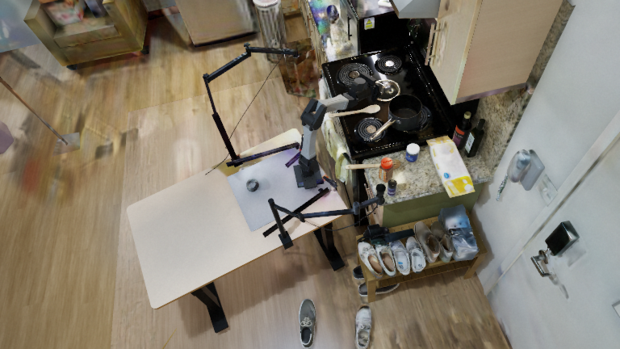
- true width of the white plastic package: 0.5 ft.
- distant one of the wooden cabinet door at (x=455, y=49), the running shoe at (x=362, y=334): The running shoe.
